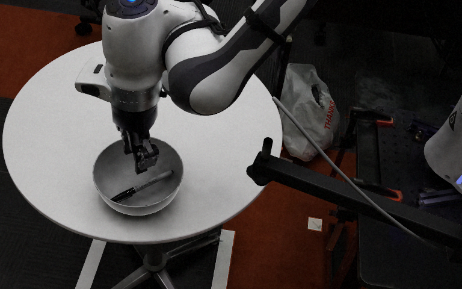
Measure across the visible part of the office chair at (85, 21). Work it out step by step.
Real size: about 9.4 cm
Opposite edges: (81, 15), (92, 31)
Size in pixels = sqrt((92 - 81)^2 + (31 - 15)^2) = 19 px
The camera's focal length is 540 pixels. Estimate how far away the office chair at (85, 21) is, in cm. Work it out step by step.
Distance = focal length * real size / size in pixels = 540 * 9.4 / 19 = 267.2 cm
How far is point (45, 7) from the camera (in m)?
2.620
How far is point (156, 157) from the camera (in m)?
0.893
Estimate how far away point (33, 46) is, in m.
2.427
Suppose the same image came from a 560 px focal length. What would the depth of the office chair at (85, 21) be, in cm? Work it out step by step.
Distance = focal length * real size / size in pixels = 560 * 9.4 / 19 = 277.1 cm
